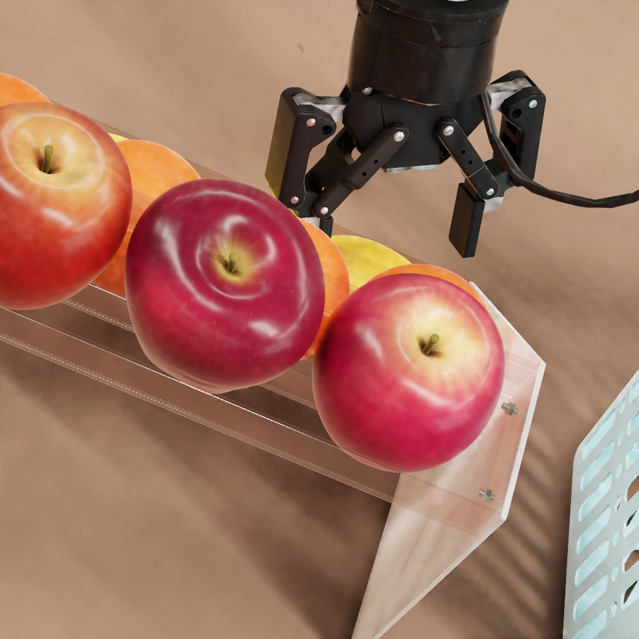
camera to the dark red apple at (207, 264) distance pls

approx. 24.5in

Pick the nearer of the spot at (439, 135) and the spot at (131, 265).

the spot at (131, 265)

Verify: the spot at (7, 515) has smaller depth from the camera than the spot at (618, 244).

yes

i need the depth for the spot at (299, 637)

approx. 33.4in

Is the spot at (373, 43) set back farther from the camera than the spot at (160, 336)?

yes

